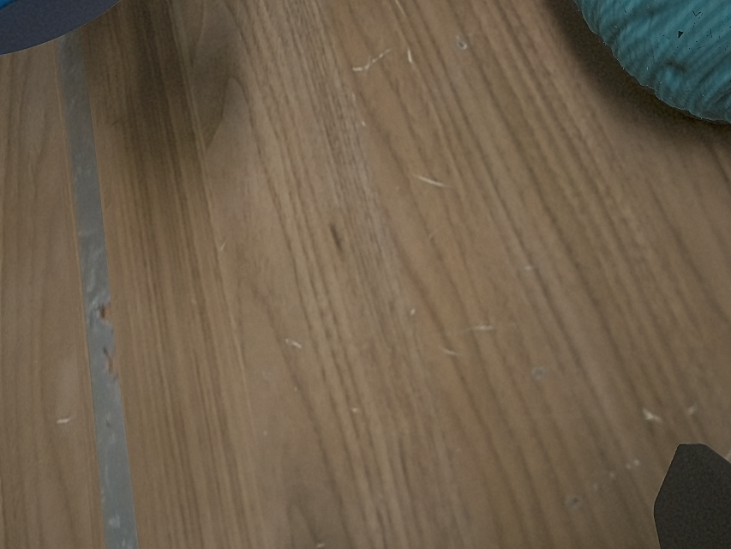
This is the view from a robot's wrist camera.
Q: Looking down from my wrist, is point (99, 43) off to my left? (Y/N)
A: Y
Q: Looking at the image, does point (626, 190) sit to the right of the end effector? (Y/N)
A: Y
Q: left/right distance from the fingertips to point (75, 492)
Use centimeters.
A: Left 10.4 centimeters
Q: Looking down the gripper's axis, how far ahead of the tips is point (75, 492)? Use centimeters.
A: 18.2 centimeters
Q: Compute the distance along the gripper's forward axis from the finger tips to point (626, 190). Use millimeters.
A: 191 millimeters
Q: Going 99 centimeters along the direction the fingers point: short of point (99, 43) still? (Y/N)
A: N
